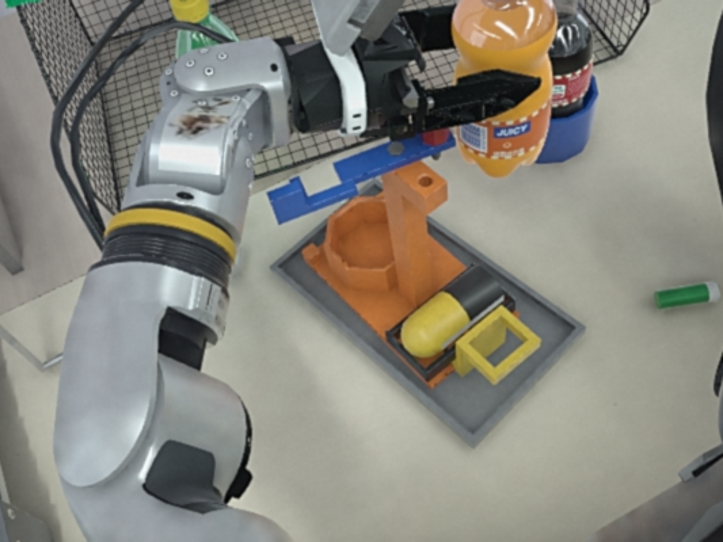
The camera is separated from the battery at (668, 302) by 0.57 metres.
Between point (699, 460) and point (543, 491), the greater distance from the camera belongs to point (543, 491).
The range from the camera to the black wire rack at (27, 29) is 0.58 metres.
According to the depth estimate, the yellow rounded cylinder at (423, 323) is 0.55 metres from the camera.
